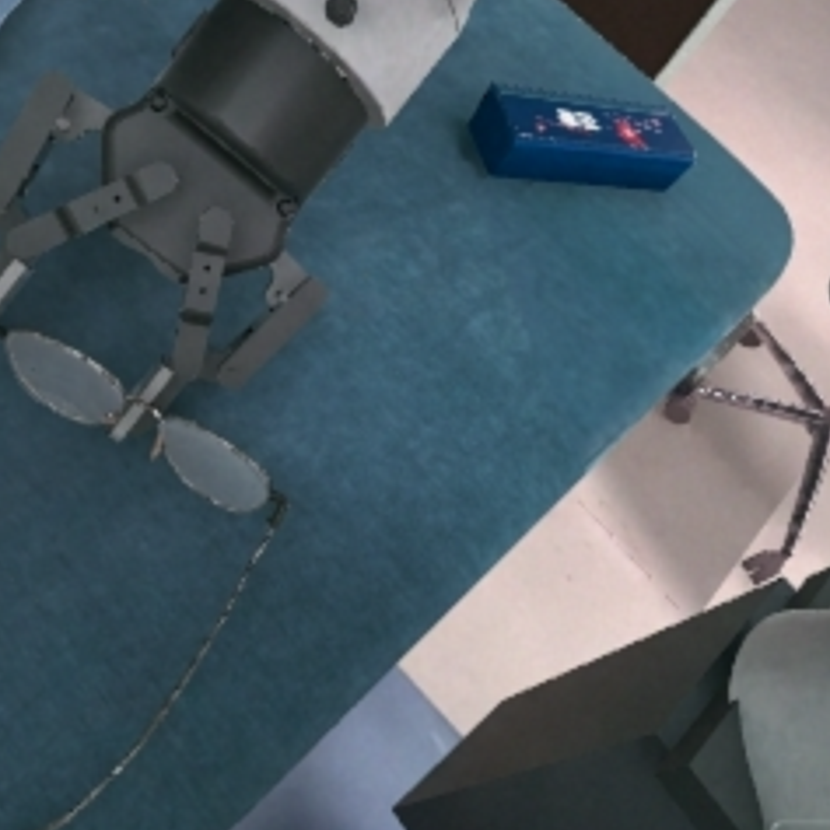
Side to side, the width of the box is about 6.5 cm.
End to end, the box spans about 16.8 cm.
Out of the box and the round metal frame glasses at (75,383), closest to the camera is the round metal frame glasses.
